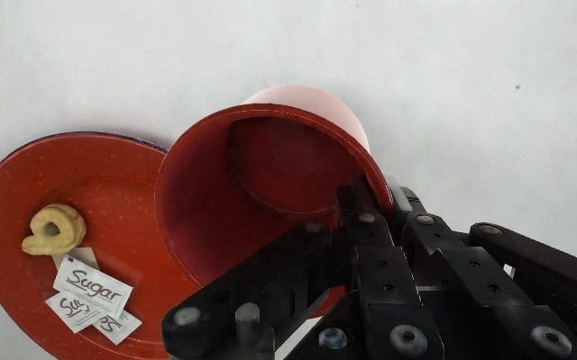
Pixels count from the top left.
<question>how far away is the white packet located at (82, 318) from the ring cookie located at (51, 232)
No need to be exact.</question>
<answer>9 cm</answer>
<question>What's the depth to the white packet located at (82, 318)? No need to be exact.</question>
<answer>35 cm</answer>
<question>How far into the scene is the ring cookie located at (51, 232), counting from the camera? No need to be exact.</question>
<answer>32 cm</answer>
<question>30 cm: is the point at (355, 191) farther than that from the camera? (Y/N)</question>
<answer>N</answer>
<question>What distance is the point at (516, 111) from the camera at? No need to be exact.</question>
<answer>25 cm</answer>
<question>Report the depth value at the point at (151, 301). No need to be exact.</question>
<answer>35 cm</answer>
<question>At what distance from the camera does the point at (521, 62) appear? No need to be exact.</question>
<answer>23 cm</answer>
<question>So how far away from us is the point at (509, 211) in this picture? No need to be exact.</question>
<answer>27 cm</answer>
